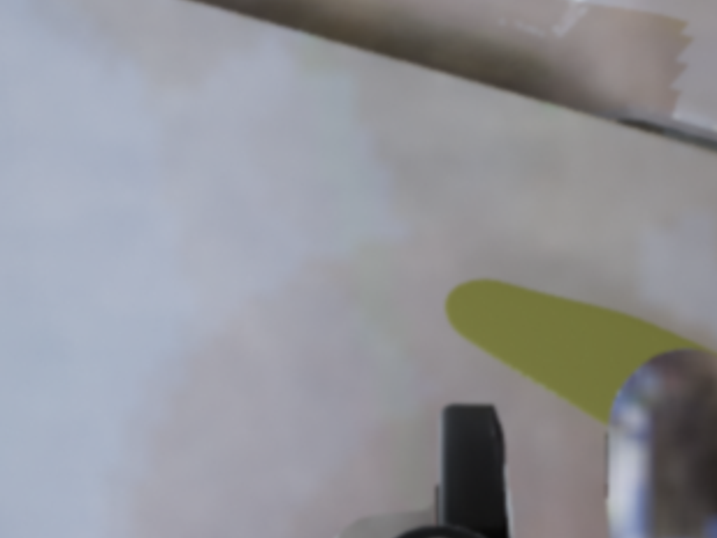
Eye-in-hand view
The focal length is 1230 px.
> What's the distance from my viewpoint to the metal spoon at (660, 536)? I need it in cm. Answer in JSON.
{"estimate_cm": 14.5}
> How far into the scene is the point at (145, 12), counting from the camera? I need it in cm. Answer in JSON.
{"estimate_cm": 24.8}
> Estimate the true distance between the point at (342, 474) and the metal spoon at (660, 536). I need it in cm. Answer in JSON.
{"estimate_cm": 7.8}
